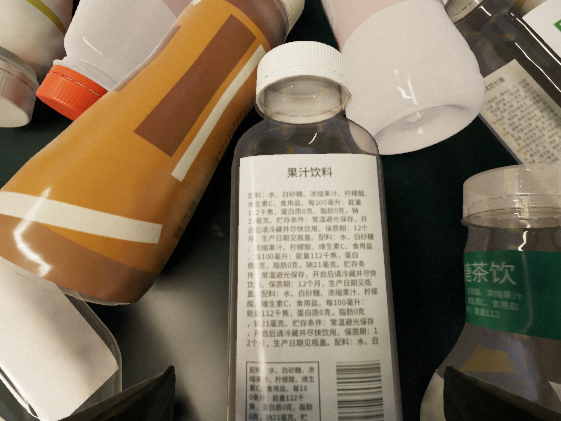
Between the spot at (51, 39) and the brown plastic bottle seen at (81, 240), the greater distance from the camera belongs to the spot at (51, 39).
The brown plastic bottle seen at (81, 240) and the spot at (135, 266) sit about 0.7in from each other.
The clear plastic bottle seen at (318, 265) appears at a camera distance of 3.6in.
